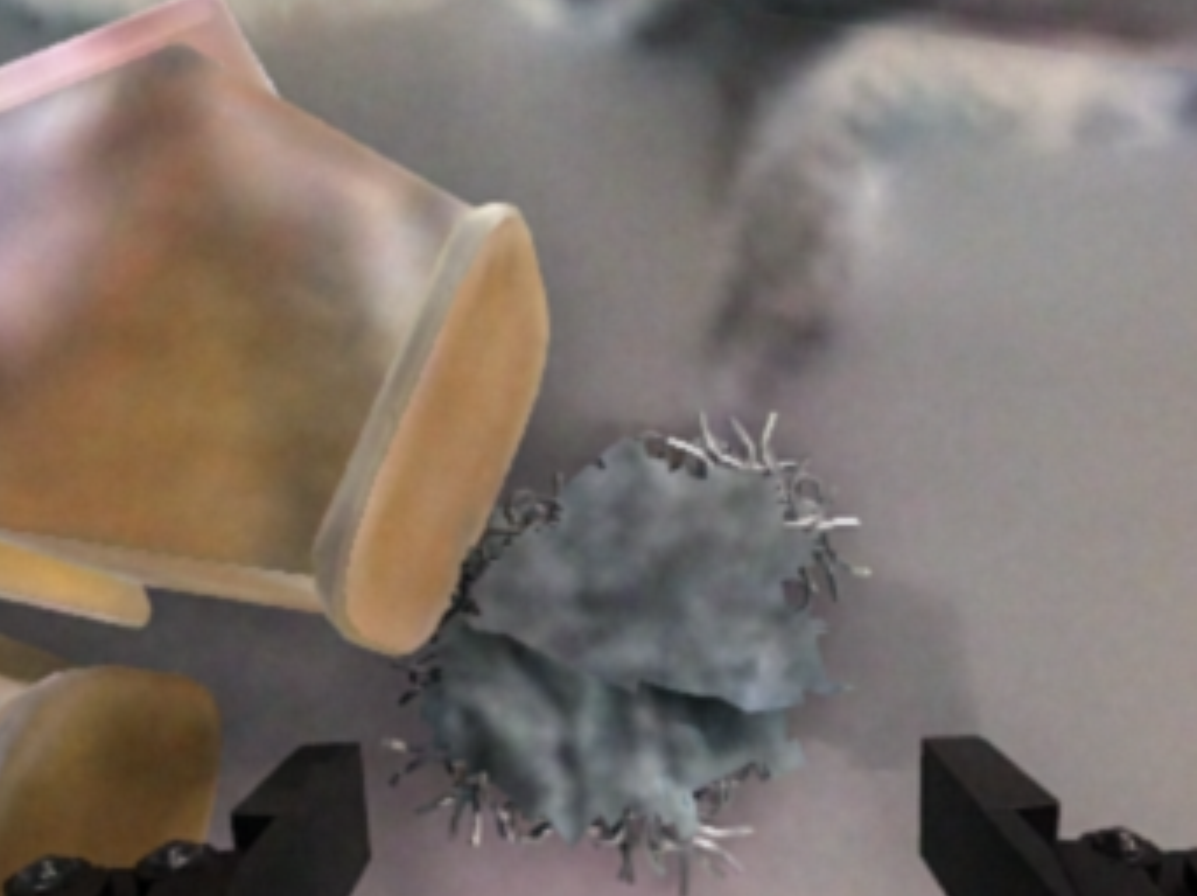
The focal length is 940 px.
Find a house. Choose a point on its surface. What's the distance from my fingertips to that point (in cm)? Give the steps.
Where the fingertips would meet: pixel (643, 808), depth ≈ 11.2 cm
House: pixel (187, 390), depth ≈ 9.9 cm
Forward = object depth - fingertip depth = 9.9 - 11.2 = -1.3 cm
Right of the fingertips ≈ -4.8 cm
Down from the fingertips ≈ -4.7 cm
Distance = sqrt(forward^2 + right^2 + down^2) = sqrt((-1.3)^2 + (-4.8)^2 + (-4.7)^2) = 6.8 cm
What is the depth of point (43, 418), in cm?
9.9
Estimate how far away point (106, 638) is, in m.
0.137
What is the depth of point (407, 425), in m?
0.095
